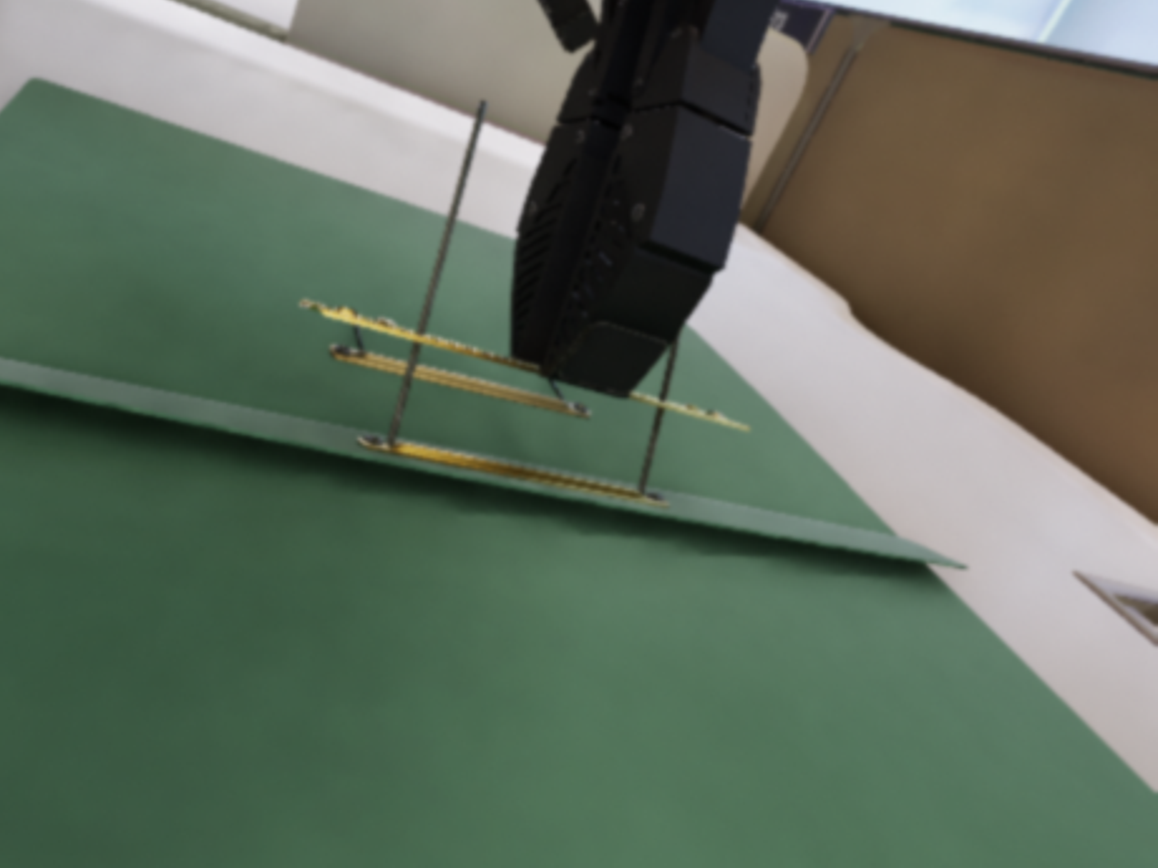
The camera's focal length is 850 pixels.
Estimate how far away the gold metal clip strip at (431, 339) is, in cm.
22.6
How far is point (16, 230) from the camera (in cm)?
26.4
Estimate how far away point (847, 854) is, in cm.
17.3
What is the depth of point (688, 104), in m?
0.21
